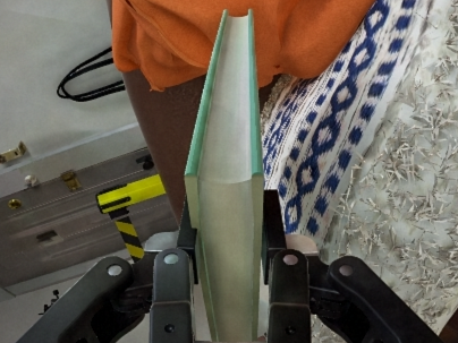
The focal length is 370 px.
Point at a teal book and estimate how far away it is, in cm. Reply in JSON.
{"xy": [225, 189], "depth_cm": 12.6}
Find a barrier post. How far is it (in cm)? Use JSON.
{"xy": [129, 193], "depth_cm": 105.5}
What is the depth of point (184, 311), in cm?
9.4
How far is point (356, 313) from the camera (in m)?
0.12
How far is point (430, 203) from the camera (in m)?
0.21
